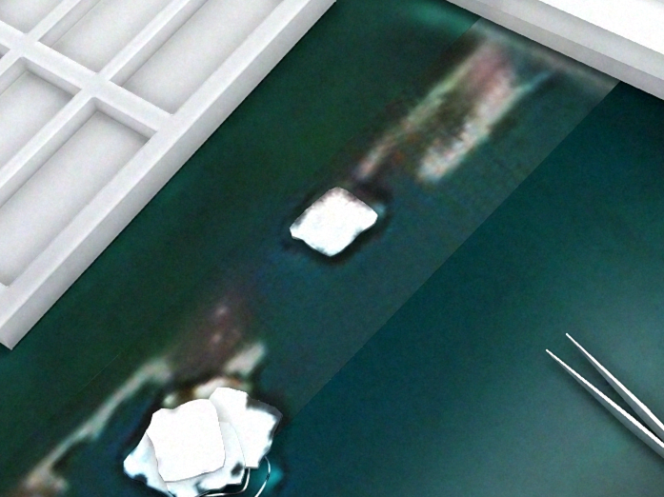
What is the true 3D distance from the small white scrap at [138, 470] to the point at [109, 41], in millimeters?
265 millimeters
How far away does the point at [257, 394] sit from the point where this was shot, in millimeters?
589 millimeters
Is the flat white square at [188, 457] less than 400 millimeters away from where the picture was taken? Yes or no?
no
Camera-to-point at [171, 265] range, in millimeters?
632 millimeters
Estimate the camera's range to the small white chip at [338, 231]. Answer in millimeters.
634 millimeters
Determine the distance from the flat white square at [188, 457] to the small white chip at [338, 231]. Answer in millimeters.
145 millimeters
